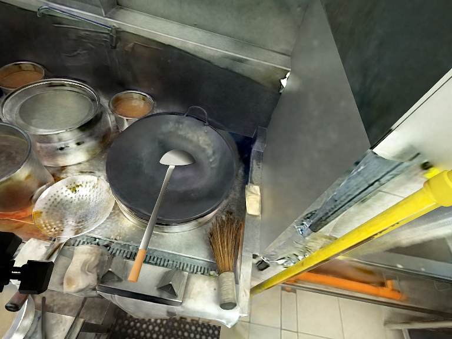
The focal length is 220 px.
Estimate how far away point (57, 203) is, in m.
0.776
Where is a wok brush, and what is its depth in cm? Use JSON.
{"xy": [223, 241], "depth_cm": 75.4}
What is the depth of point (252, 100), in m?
0.982
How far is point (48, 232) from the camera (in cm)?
69.0
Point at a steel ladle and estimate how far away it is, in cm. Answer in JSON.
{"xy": [179, 159], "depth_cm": 80.6}
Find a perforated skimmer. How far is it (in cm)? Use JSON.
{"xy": [82, 202], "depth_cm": 81.1}
